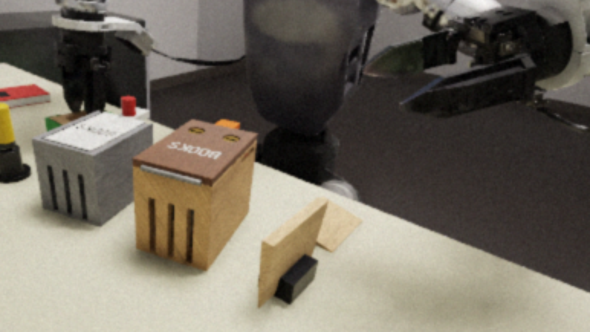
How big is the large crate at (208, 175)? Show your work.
Actual size: about 15.0 cm
Edge pixels: (182, 264), (198, 120)
Size in pixels = sqrt((198 - 182)^2 + (264 - 120)^2) = 145 px
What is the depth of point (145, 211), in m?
0.379
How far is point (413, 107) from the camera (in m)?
0.280
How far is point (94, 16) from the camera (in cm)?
50.4
